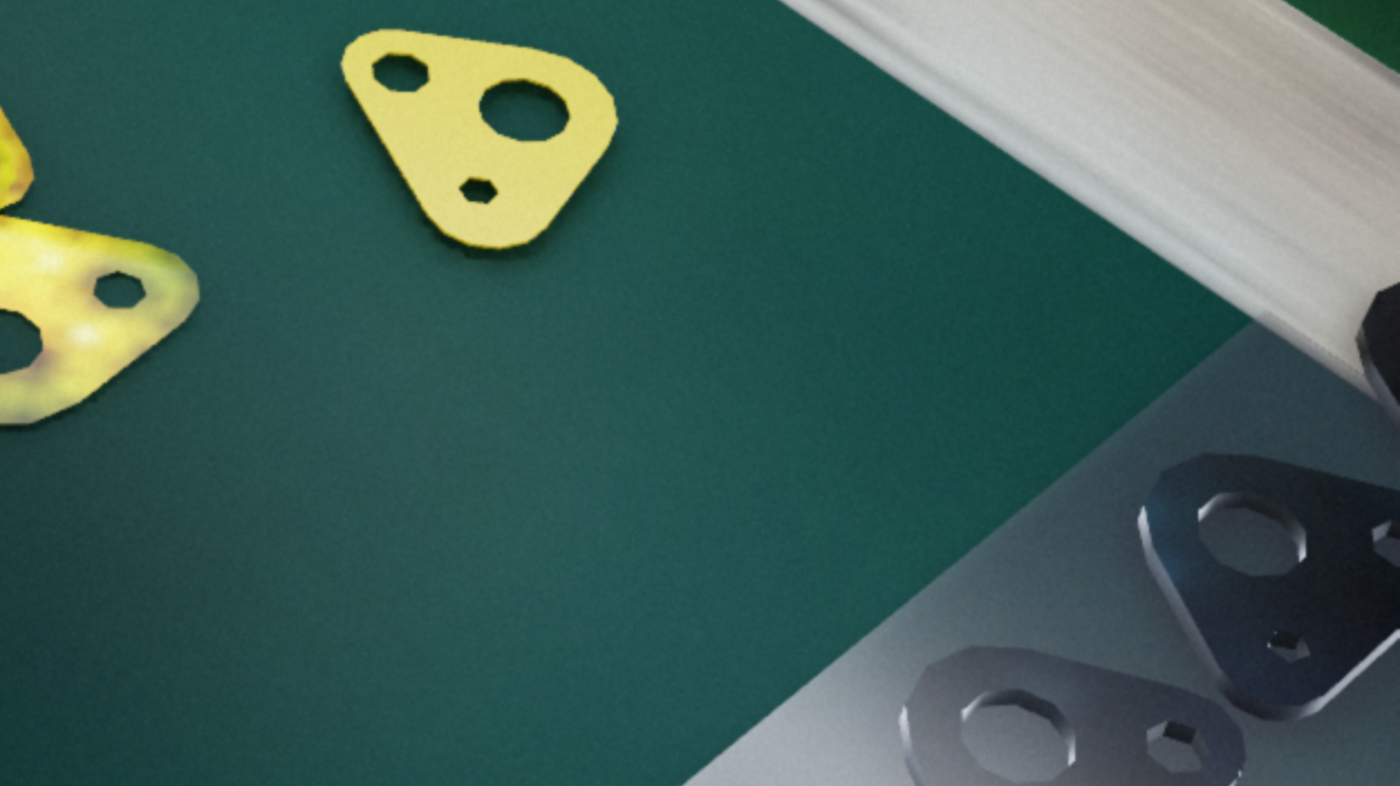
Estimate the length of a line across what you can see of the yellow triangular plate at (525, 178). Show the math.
Actual size ≈ 2.0 cm
Edge pixels: (374, 129), (598, 161)
Size in pixels = sqrt((598 - 374)^2 + (161 - 129)^2) = 226 px
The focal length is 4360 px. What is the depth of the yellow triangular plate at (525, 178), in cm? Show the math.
Distance = focal length * actual size / size in pixels = 4360 * 2.0 / 226 = 38.6 cm
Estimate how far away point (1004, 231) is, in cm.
38.3
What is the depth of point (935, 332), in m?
0.373
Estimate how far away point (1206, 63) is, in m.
0.401
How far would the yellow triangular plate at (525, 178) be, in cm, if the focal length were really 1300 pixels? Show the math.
Distance = focal length * actual size / size in pixels = 1300 * 2.0 / 226 = 11.5 cm
